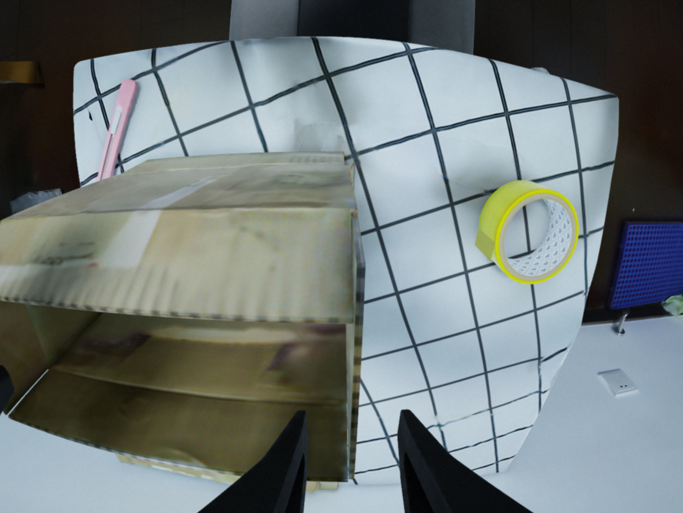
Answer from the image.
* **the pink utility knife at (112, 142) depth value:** 30 cm
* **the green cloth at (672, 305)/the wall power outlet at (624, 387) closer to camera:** the wall power outlet
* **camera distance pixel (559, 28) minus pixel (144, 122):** 40 cm
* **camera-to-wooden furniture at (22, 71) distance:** 64 cm
